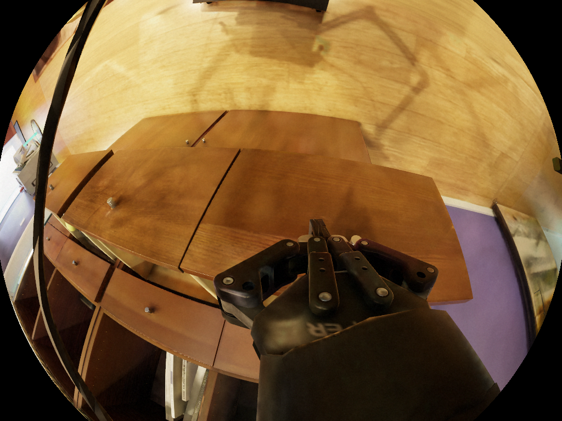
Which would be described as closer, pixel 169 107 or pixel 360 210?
pixel 360 210

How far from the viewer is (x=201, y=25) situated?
612 mm

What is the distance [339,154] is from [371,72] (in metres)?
0.49

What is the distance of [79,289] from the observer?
1.112ft

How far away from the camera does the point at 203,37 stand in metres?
0.67

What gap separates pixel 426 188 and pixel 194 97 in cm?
120.1

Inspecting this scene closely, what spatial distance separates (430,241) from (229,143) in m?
0.74

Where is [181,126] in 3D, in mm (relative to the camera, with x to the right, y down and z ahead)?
(-531, -446, 890)

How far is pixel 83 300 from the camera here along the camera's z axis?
44.9cm

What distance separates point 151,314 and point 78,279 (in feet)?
1.09

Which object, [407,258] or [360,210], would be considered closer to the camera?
[407,258]

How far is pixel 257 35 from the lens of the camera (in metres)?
0.66

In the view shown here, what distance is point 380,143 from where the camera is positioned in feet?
3.25

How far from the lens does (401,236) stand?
204 millimetres

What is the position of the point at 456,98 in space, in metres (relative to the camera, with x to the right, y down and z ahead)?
(0.942, -0.600, 0.630)

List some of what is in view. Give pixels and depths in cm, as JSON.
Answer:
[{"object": "closed drawer", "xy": [90, 267], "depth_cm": 37.5}]

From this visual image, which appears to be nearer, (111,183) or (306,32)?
(111,183)

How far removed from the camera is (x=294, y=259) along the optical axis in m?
0.12
